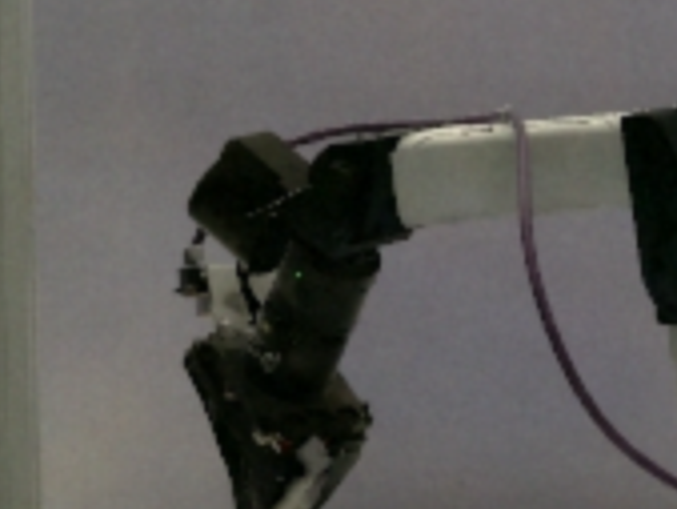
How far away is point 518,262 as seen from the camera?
3903 mm

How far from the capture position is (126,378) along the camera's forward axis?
395.8 centimetres

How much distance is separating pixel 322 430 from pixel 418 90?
0.662 metres

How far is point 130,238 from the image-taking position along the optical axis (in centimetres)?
393.6

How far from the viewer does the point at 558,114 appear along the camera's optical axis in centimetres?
387.6

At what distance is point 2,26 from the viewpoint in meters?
2.492

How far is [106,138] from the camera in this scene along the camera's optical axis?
3.924 meters

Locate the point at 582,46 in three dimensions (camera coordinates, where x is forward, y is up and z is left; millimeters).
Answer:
(3863, 152, -178)

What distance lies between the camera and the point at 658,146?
3026 millimetres

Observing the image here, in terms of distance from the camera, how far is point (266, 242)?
3.242 meters

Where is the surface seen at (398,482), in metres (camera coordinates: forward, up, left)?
(3.952, -0.170, -0.045)

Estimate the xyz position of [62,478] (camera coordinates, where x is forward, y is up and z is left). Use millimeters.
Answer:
(3979, -168, 207)

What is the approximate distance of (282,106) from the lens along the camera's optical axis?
3.902m
